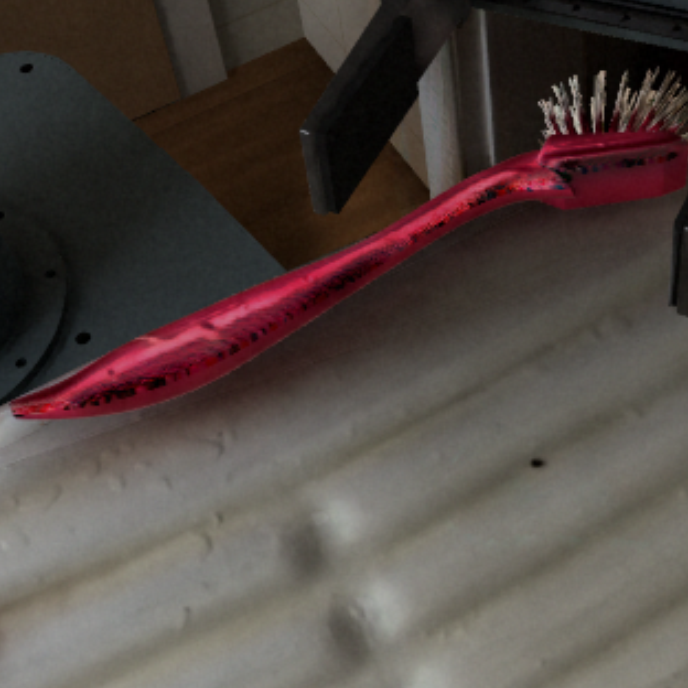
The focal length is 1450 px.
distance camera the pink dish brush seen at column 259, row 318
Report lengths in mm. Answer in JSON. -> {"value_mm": 476}
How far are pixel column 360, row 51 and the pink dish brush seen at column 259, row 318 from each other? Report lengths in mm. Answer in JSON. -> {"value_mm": 123}
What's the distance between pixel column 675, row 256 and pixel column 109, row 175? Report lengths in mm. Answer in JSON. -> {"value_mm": 933}
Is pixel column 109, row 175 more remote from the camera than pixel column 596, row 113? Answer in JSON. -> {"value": true}
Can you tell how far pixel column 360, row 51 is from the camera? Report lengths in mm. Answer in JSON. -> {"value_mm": 380}
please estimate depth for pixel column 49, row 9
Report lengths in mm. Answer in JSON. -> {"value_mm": 1593}
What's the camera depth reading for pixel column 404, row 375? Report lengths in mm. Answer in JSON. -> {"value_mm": 502}
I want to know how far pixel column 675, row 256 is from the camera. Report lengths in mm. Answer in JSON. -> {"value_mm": 333}
